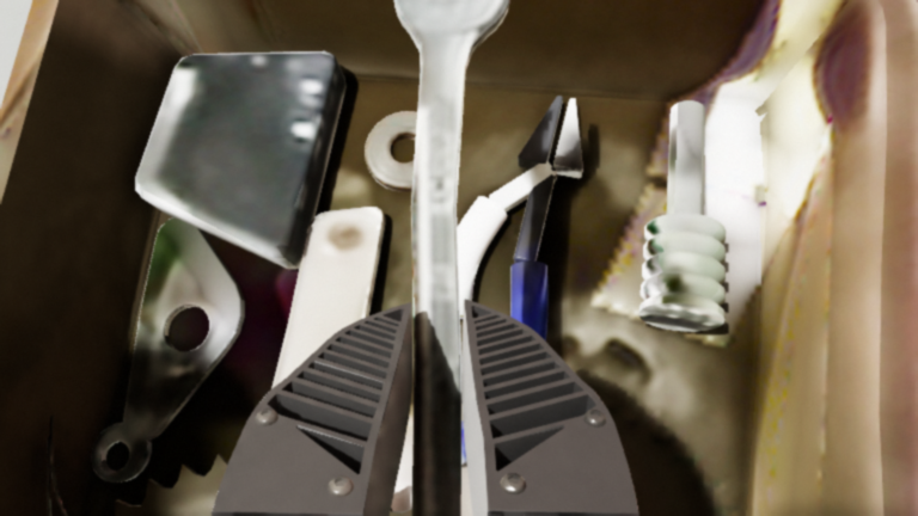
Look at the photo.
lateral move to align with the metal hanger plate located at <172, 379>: 0.113 m left
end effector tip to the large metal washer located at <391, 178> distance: 0.140 m
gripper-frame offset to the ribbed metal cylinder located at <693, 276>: 0.088 m right; 0.017 m down; 0.070 m forward
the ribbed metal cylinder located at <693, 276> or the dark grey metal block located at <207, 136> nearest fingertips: The ribbed metal cylinder
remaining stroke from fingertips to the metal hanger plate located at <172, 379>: 0.085 m
